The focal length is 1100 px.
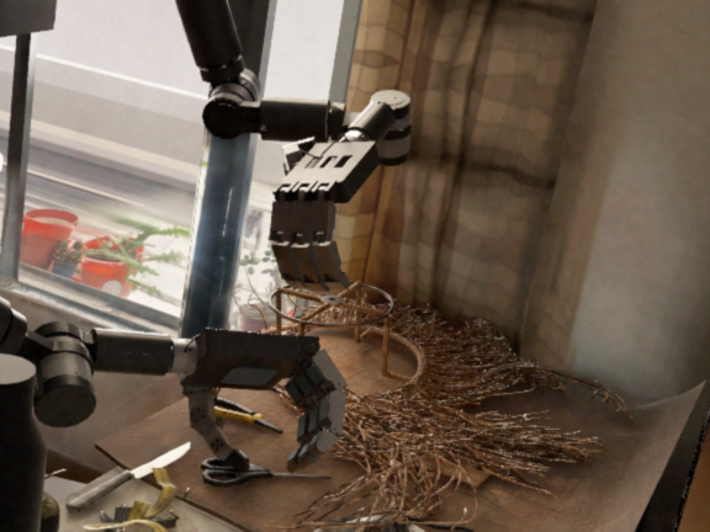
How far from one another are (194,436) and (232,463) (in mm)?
122

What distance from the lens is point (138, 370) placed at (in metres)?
1.274

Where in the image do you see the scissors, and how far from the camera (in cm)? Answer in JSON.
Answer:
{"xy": [210, 469], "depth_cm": 135.7}

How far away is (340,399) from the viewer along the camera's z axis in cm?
133.7

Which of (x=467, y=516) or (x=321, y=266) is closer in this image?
(x=467, y=516)

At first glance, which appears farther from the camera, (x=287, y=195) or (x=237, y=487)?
(x=287, y=195)

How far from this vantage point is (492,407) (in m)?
1.704

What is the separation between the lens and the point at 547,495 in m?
1.460

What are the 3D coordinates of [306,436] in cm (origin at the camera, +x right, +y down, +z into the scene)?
(-6.1, 21.2, 136.9)

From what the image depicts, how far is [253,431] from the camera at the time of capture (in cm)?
149.0

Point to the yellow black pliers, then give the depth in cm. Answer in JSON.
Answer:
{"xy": [237, 413], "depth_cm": 150.9}

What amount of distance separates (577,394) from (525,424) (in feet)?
0.648

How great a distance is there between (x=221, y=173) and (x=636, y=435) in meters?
0.969

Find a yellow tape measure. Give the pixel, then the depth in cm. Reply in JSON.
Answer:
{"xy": [138, 510], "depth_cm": 121.4}

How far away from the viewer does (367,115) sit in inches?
65.57

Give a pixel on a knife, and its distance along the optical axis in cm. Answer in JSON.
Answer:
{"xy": [142, 471], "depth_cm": 133.0}

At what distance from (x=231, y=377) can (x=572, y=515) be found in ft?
1.557

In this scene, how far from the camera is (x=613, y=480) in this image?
1523mm

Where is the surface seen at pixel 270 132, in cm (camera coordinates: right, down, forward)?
(-13.5, -21.4, 175.7)

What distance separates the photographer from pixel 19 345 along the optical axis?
1.149 m

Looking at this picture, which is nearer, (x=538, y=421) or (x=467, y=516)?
(x=467, y=516)
